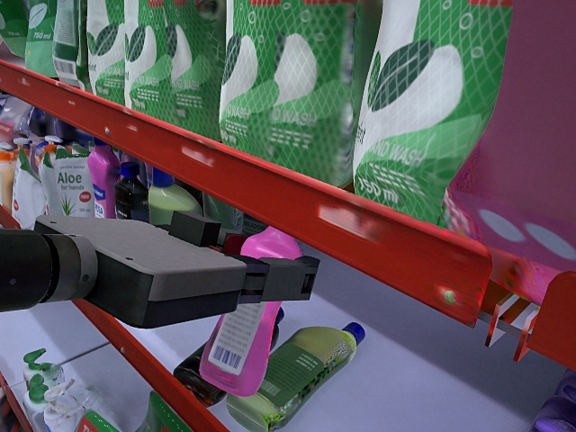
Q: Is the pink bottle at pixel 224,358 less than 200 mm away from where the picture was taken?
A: No
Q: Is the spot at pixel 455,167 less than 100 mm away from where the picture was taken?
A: No
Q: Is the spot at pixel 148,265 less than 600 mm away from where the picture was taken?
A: Yes
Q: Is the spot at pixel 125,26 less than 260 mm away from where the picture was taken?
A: No
